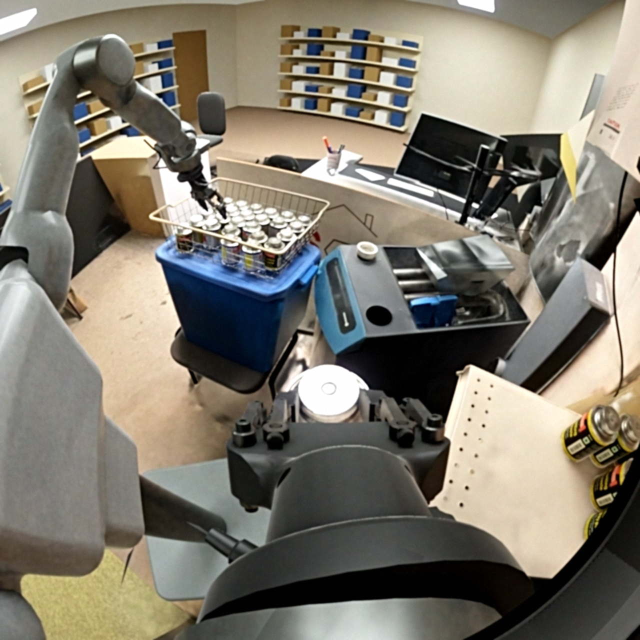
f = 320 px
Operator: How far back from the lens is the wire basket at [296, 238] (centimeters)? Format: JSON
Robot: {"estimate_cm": 93.4}
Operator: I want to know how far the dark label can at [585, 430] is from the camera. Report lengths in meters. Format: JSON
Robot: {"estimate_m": 0.337}
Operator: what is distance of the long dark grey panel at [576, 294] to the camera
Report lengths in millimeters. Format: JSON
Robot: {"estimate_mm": 645}
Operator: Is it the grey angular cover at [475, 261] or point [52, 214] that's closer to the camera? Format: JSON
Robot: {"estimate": "point [52, 214]"}
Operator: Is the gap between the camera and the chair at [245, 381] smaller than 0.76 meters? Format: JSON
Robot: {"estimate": false}
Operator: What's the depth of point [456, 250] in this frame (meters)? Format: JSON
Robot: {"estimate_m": 1.072}
